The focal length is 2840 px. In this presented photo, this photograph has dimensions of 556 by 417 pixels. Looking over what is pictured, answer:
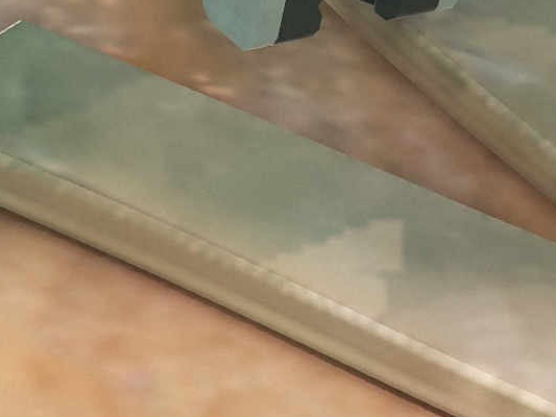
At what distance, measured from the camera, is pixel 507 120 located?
20.74 inches

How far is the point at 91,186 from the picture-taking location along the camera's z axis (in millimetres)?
481

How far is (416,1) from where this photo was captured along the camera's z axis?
1.734 feet

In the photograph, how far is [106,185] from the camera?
48.2cm

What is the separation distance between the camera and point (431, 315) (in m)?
0.465

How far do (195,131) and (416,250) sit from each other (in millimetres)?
48

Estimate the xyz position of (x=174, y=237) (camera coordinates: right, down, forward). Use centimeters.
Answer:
(-1.7, 0.5, 47.4)

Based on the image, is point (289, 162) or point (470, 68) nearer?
point (289, 162)

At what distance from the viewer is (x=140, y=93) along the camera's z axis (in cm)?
50.9

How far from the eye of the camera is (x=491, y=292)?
47.3 centimetres

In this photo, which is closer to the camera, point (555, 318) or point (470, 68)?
point (555, 318)

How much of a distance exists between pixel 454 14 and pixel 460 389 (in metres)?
0.119

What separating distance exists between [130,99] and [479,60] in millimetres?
74

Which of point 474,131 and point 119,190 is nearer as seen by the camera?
point 119,190

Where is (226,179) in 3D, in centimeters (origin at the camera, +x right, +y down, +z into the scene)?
(-0.9, -0.5, 49.0)

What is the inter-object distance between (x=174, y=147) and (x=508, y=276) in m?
0.064

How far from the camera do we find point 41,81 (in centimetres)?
50.7
